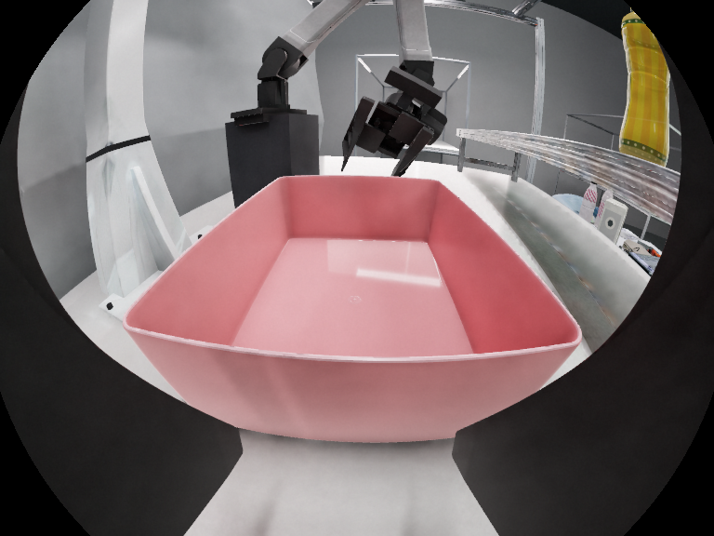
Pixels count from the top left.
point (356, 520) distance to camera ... 9.9 centimetres
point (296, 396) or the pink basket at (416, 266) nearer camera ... point (296, 396)
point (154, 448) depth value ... 3.3 centimetres
